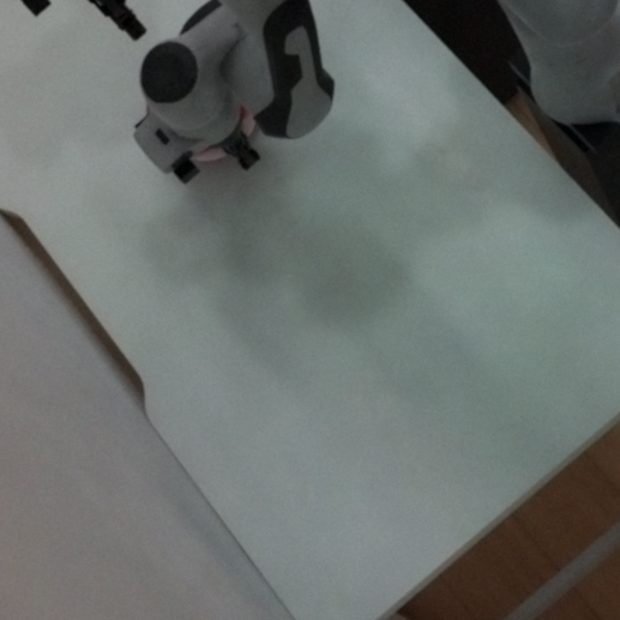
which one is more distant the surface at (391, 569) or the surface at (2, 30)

surface at (2, 30)

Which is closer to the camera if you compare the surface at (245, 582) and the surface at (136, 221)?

surface at (245, 582)

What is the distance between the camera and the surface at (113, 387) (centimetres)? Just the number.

231

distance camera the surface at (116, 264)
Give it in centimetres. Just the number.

246

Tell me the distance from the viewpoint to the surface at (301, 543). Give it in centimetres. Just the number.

225

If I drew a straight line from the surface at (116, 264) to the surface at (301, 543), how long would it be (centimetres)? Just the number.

47

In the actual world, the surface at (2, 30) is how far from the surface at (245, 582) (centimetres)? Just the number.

95

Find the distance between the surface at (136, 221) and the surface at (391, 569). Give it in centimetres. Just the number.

60

